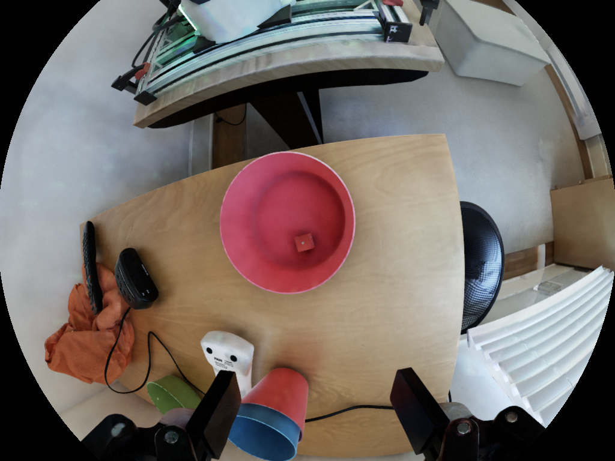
Question: How far is the box located at (468, 63) located from the red cup located at (277, 386), in millimetres?
Answer: Roughly 1460 mm

Question: The spot at (239, 20) is how far from the camera, in millimetres?
Answer: Roughly 186 mm

Question: Work out how far the red cup located at (277, 386) is from the camera's viewpoint. Give it in millimetres.
Answer: Roughly 177 mm

Question: The spot at (239, 110) is how far from the camera, in millimetres?
Answer: Roughly 1064 mm

